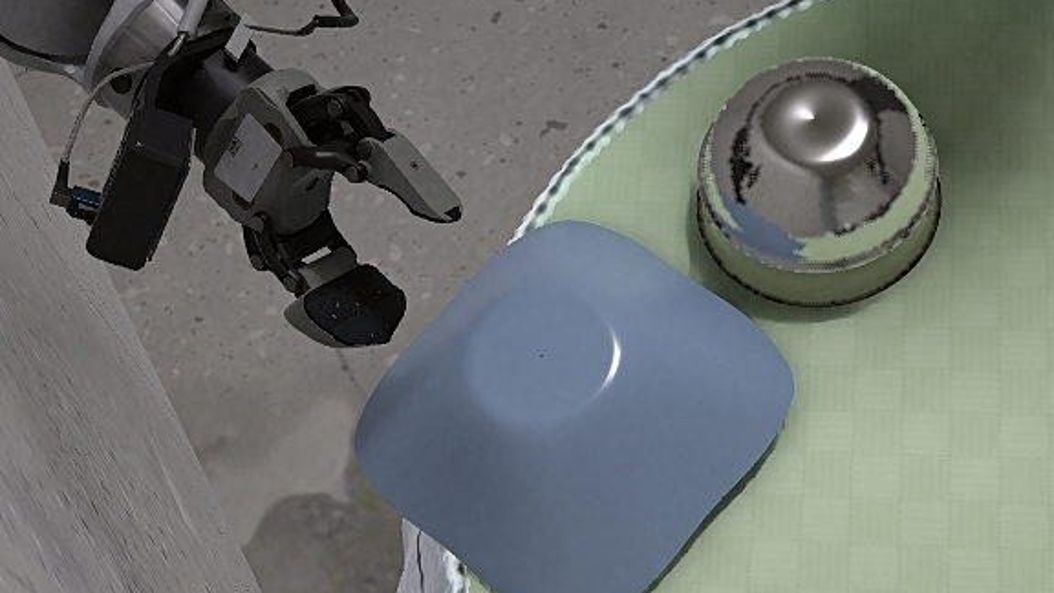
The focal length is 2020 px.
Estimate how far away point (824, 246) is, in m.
0.989
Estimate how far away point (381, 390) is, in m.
1.035
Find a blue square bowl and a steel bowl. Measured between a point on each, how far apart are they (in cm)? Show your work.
Blue square bowl: at (522, 383), depth ≈ 95.6 cm
Steel bowl: at (791, 185), depth ≈ 97.9 cm
Gap in the image plane ≈ 16.1 cm
Depth gap = 97.9 - 95.6 = 2.3 cm
Straight-line distance = √(gap in the image plane² + depth gap²) = √(16.1² + 2.3²) = 16.3 cm
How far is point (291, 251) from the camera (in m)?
0.968
